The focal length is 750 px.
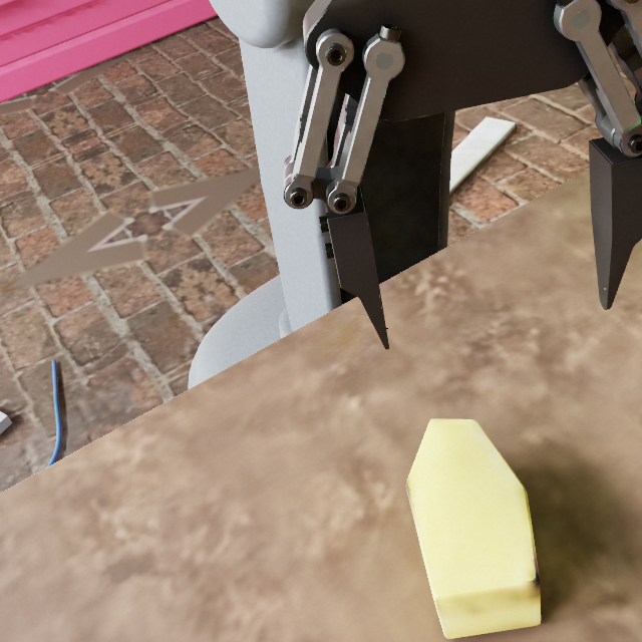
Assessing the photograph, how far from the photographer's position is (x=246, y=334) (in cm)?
123.3

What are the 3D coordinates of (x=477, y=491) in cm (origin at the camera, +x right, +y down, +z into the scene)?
(6.9, 7.5, 33.0)

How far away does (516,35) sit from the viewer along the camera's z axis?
0.671ft

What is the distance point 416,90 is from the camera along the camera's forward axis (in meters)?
0.212

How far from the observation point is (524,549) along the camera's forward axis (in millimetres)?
307

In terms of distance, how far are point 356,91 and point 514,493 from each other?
19.5 centimetres

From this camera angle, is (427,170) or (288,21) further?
(427,170)

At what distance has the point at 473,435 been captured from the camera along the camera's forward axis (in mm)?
353

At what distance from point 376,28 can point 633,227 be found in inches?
4.14

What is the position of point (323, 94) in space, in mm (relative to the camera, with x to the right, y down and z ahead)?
(1, -62, 205)

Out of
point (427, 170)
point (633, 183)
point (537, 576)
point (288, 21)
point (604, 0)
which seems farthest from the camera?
point (427, 170)

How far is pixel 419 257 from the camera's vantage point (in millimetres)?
980

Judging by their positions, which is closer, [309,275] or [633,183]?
[633,183]

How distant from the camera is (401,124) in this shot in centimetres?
79.5

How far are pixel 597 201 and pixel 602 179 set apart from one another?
11mm

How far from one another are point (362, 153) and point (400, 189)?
0.667 meters

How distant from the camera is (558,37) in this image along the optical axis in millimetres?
205

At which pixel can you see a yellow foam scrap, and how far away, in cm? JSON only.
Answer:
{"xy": [473, 486], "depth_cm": 33.2}
